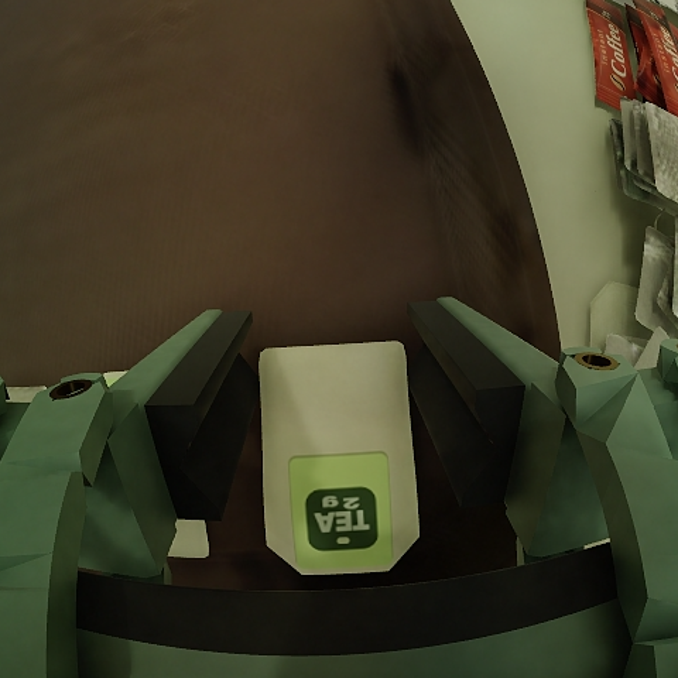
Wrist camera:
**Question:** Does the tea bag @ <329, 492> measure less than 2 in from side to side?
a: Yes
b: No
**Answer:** a

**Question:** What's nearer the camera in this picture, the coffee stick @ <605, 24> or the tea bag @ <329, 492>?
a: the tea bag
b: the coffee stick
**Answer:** a

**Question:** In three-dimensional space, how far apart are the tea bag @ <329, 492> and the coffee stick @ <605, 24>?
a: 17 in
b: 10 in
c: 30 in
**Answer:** b

